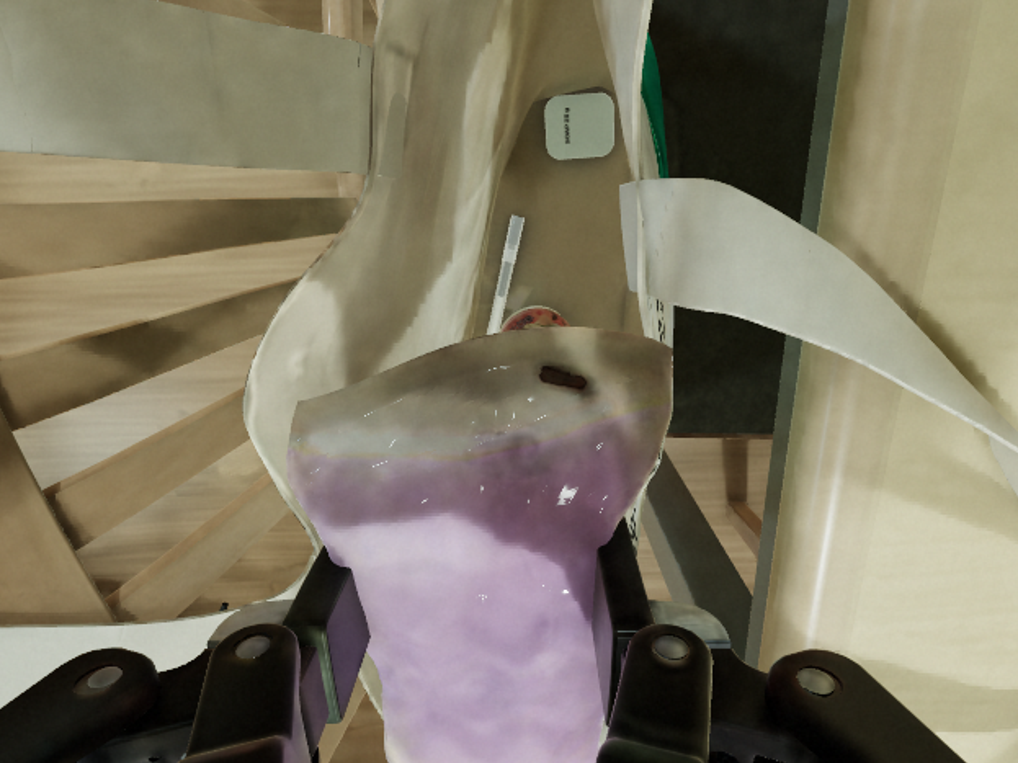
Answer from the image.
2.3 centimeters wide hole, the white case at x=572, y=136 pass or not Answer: no
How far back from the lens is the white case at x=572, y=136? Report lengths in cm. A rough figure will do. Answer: 46 centimeters
